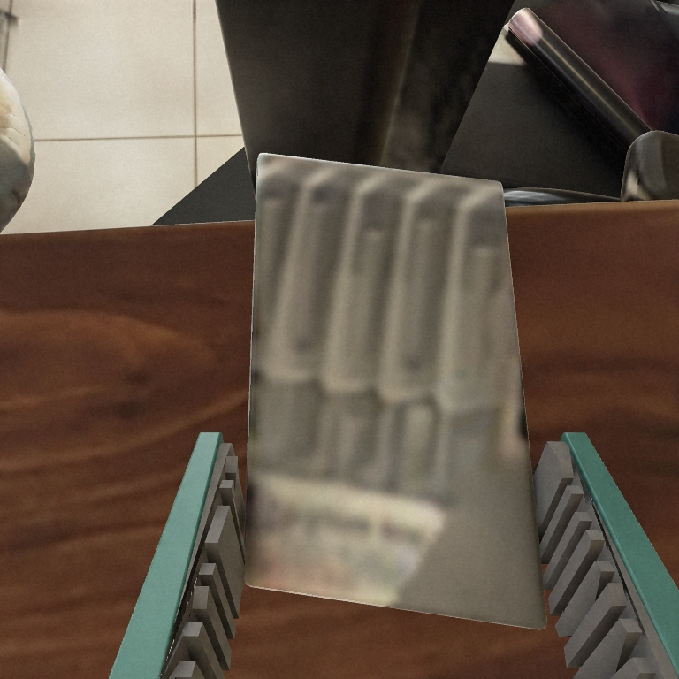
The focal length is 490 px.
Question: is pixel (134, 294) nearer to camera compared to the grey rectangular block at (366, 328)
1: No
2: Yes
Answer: 1

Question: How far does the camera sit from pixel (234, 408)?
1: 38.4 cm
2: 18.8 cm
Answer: 2

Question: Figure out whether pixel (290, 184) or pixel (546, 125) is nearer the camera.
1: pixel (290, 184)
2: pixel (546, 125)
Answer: 1

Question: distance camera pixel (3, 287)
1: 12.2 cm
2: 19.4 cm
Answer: 2

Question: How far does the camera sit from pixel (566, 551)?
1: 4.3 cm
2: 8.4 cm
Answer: 2

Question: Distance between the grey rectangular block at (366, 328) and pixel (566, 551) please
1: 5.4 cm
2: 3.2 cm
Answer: 1

